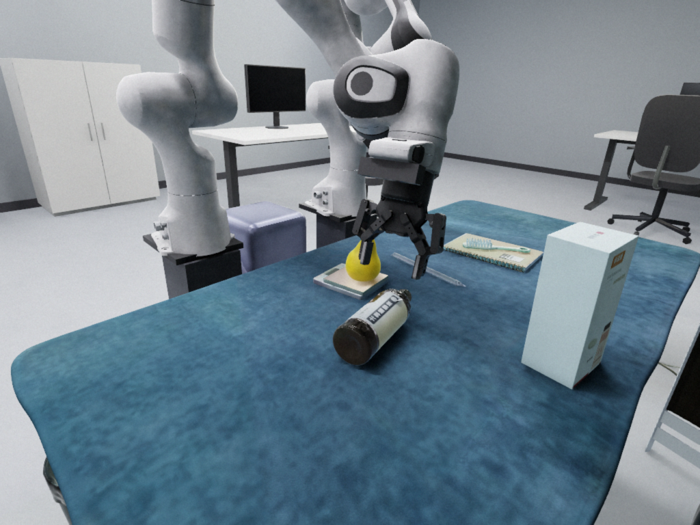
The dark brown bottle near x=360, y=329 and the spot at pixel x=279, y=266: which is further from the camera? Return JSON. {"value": "spot at pixel x=279, y=266"}
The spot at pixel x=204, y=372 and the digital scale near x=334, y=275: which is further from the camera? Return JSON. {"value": "digital scale near x=334, y=275"}
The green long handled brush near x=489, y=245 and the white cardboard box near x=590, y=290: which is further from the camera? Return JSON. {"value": "green long handled brush"}
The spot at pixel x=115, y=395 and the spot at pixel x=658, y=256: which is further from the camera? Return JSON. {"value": "spot at pixel x=658, y=256"}
